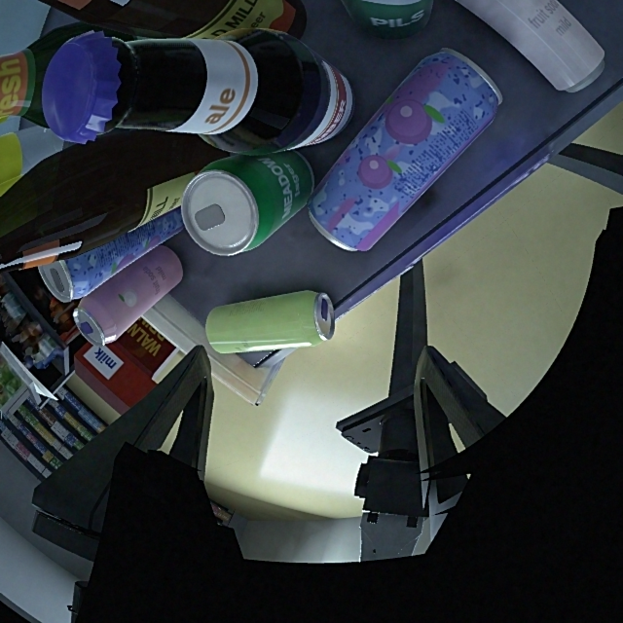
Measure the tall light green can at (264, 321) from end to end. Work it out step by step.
True size ≈ 14.7 cm
Endpoints: (205, 328), (334, 315)
Size in the image = √((334 - 205)² + (328 - 315)²) = 130 px
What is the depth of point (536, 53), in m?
0.115
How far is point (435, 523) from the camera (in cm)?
8.8
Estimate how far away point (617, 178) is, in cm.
24.2
